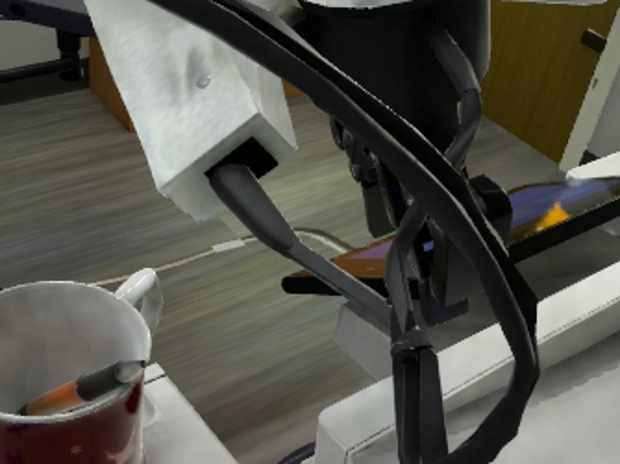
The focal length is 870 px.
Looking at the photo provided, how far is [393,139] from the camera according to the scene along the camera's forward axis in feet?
0.449

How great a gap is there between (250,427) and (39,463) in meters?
1.417

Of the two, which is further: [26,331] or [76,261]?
[76,261]

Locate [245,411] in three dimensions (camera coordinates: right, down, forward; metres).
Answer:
(-0.135, 0.374, 1.800)

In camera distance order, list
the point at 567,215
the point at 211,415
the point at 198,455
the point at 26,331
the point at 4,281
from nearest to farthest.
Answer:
the point at 26,331 → the point at 198,455 → the point at 567,215 → the point at 211,415 → the point at 4,281

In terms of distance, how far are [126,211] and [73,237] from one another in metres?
0.172

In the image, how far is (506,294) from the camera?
0.482 ft

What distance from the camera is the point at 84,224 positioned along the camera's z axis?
2218mm

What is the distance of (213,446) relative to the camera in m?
0.480

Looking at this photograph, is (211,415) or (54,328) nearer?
(54,328)

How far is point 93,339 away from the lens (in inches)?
17.62

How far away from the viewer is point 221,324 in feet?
6.552

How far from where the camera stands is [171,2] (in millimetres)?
129

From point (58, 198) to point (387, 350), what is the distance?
6.022 feet

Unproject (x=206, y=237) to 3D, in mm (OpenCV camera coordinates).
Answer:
(-267, 15, 2247)

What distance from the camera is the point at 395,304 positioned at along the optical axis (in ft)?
0.680
